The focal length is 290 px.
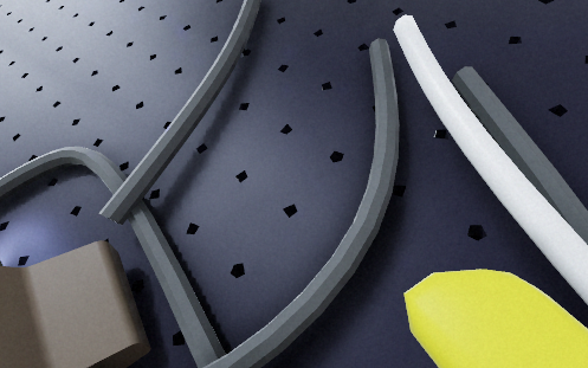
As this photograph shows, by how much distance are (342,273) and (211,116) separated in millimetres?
111

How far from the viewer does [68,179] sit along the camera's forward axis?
167mm

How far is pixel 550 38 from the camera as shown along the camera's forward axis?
0.122 metres

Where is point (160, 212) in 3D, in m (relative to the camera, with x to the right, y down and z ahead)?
(-0.057, 0.014, 0.136)

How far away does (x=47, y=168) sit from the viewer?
16.4 centimetres

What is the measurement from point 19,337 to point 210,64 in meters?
0.150

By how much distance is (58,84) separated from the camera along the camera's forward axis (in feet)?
0.727

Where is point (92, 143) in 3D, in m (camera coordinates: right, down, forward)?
(-0.106, -0.019, 0.176)

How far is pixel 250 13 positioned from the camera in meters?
0.180

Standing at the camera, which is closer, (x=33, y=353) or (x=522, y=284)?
(x=522, y=284)

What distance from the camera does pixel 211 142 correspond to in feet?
0.491

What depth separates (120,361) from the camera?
0.319 feet

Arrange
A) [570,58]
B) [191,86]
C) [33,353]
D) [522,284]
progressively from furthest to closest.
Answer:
[191,86] > [570,58] > [33,353] > [522,284]

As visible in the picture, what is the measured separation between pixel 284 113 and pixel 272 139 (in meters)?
0.016

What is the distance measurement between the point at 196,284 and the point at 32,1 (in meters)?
0.345

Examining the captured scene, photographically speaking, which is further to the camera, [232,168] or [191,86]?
[191,86]

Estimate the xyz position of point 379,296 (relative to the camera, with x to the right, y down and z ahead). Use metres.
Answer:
(0.028, 0.037, 0.089)

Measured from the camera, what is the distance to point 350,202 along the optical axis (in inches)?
4.32

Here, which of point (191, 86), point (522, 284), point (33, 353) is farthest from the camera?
point (191, 86)

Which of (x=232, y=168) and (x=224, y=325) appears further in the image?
(x=232, y=168)

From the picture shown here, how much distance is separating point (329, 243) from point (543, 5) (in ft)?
0.484

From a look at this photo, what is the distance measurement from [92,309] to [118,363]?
0.066 ft

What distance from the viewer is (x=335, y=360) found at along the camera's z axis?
83 mm
